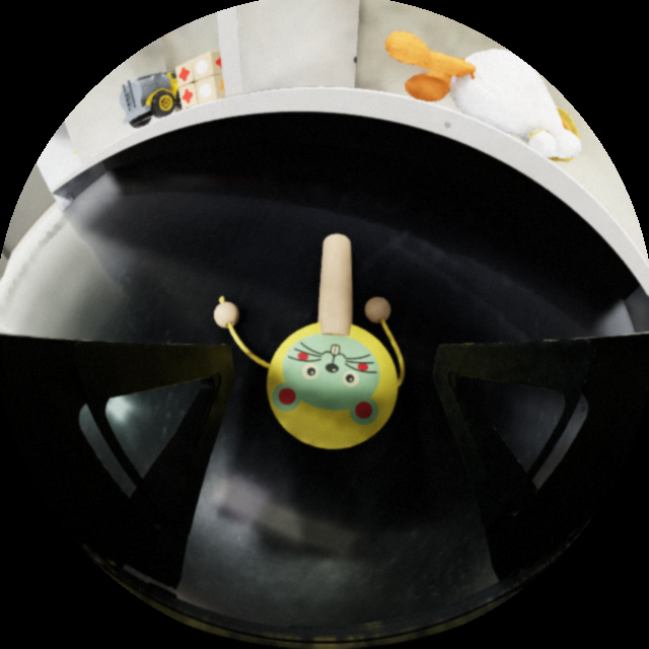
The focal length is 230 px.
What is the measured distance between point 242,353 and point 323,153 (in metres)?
0.27

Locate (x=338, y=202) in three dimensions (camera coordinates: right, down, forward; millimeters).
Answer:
(11, -97, 163)

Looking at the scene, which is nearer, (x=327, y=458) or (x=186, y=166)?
(x=327, y=458)

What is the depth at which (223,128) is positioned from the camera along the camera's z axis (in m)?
0.26

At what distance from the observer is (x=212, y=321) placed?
10.6cm

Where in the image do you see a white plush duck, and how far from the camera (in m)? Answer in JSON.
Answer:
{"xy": [427, 89], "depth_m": 0.088}

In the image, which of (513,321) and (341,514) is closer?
(341,514)

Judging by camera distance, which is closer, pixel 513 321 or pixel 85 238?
pixel 513 321

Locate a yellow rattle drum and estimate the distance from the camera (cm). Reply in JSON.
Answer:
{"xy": [356, 381], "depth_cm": 8.2}

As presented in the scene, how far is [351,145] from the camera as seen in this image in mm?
240

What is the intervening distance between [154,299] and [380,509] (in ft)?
0.53

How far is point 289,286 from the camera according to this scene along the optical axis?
117mm

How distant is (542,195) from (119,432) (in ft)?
1.47

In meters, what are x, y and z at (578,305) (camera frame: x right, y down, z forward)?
(0.249, -0.018, 0.122)

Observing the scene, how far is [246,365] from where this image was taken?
95 millimetres

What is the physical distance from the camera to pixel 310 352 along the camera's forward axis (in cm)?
8.7

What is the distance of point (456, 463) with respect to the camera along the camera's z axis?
73 millimetres

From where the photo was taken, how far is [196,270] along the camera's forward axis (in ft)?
0.41

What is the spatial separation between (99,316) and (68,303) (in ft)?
0.25
